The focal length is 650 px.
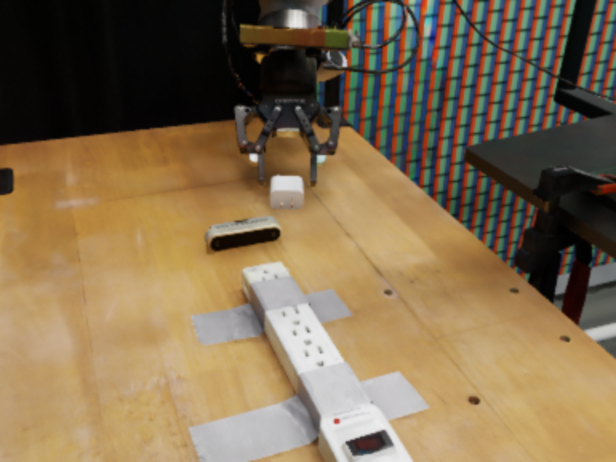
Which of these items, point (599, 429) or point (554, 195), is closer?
point (599, 429)

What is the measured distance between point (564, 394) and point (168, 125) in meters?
0.769

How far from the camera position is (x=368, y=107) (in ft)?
4.389

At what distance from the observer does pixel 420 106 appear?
54.52 inches

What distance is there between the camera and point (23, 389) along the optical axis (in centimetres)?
53.9

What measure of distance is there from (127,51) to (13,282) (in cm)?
47.3

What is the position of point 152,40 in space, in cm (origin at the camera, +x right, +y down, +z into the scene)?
(-24.7, -30.3, 101.9)

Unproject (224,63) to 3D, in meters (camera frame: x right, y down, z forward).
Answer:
(-0.140, -0.282, 1.080)

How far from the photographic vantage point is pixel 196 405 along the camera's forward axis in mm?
530

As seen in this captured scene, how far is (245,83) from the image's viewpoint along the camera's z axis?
110.9 cm

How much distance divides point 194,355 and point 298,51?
16.93 inches

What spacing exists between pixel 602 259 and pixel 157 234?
4.864 ft

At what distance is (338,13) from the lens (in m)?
0.972

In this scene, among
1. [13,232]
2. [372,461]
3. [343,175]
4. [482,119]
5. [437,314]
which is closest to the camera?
[372,461]

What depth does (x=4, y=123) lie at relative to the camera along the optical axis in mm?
964

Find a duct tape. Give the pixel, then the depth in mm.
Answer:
(335, 392), 508 mm

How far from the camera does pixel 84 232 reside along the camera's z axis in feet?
2.480

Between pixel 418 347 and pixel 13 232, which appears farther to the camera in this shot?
pixel 13 232
